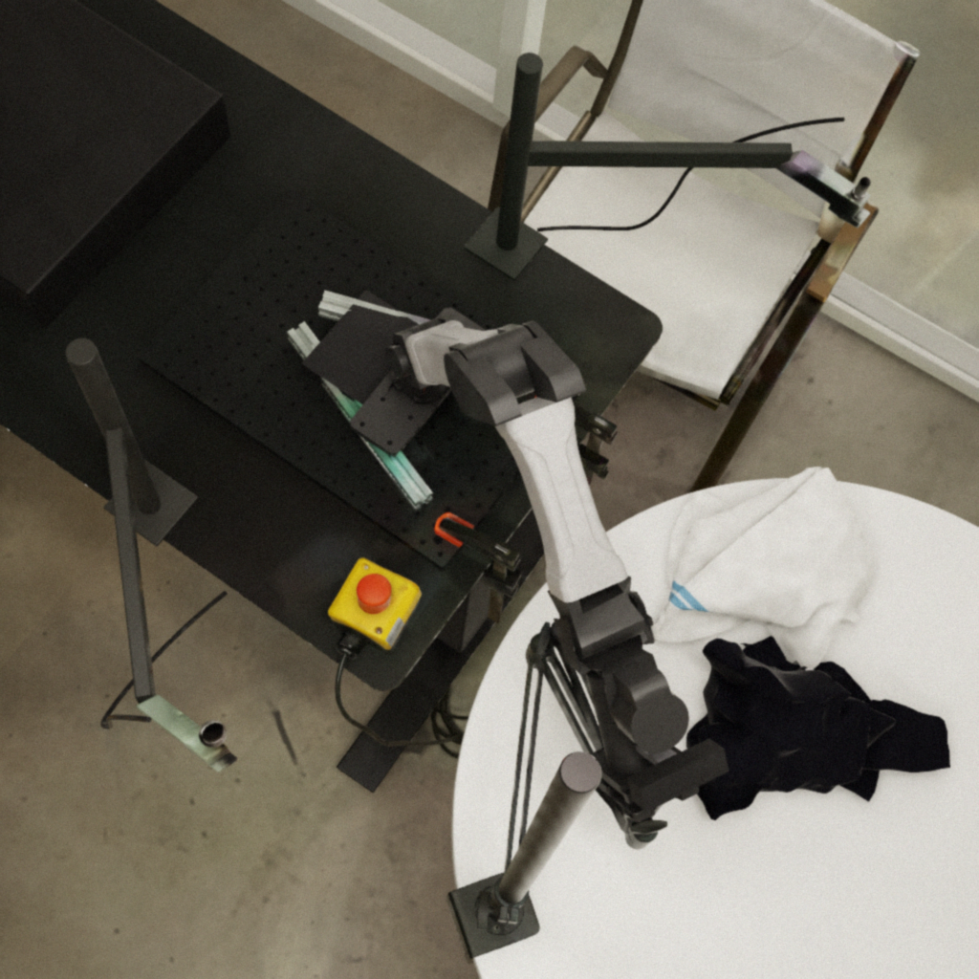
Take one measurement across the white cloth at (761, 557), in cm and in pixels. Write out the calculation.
Actual size ≈ 25.4 cm
Edges: (670, 541), (872, 577)
Size in pixels = sqrt((872 - 670)^2 + (577 - 541)^2) = 205 px
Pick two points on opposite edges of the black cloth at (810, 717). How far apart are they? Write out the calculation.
Actual size ≈ 25.9 cm
Edges: (687, 732), (906, 706)
Size in pixels = sqrt((906 - 687)^2 + (732 - 706)^2) = 221 px
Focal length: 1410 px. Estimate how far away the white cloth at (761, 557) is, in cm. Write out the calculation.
Depth = focal length * actual size / size in pixels = 1410 * 25.4 / 205 = 174.7 cm
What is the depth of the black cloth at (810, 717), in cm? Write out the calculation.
Depth = focal length * actual size / size in pixels = 1410 * 25.9 / 221 = 165.2 cm
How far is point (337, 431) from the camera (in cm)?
168.9
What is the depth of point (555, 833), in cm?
103.4
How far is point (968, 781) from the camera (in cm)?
170.4
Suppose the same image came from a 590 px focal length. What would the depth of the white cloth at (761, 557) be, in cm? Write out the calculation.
Depth = focal length * actual size / size in pixels = 590 * 25.4 / 205 = 73.1 cm
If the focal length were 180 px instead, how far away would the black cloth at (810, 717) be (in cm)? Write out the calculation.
Depth = focal length * actual size / size in pixels = 180 * 25.9 / 221 = 21.1 cm
